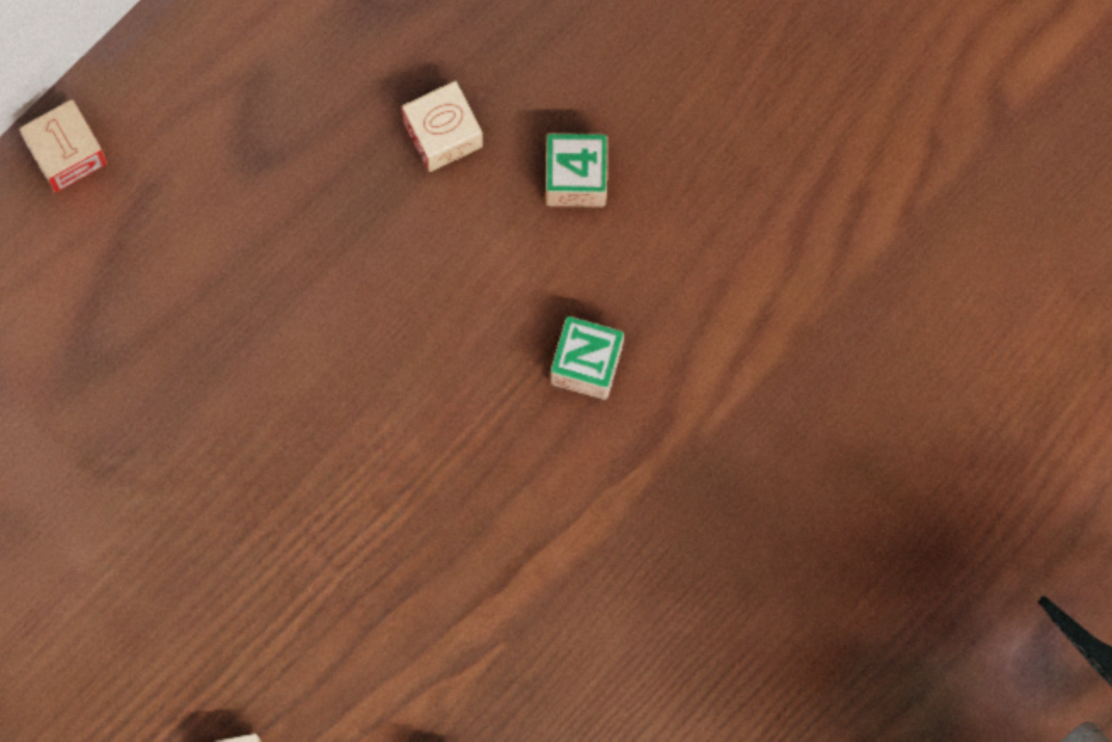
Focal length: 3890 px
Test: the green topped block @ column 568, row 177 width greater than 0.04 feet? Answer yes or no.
yes

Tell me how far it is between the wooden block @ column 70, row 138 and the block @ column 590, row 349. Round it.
around 1 foot

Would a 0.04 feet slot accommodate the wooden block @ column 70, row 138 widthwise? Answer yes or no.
no

